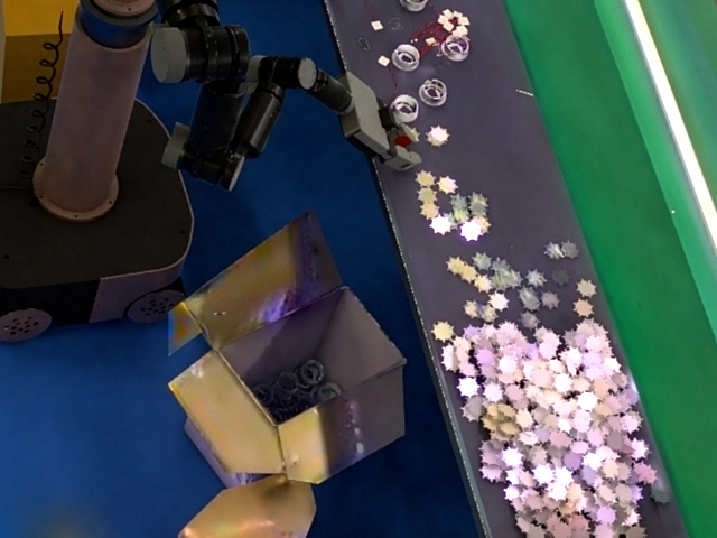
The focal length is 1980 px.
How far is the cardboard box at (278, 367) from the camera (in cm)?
411.4
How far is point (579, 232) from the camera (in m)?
4.045
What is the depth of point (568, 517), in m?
3.685
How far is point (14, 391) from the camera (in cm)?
441.6
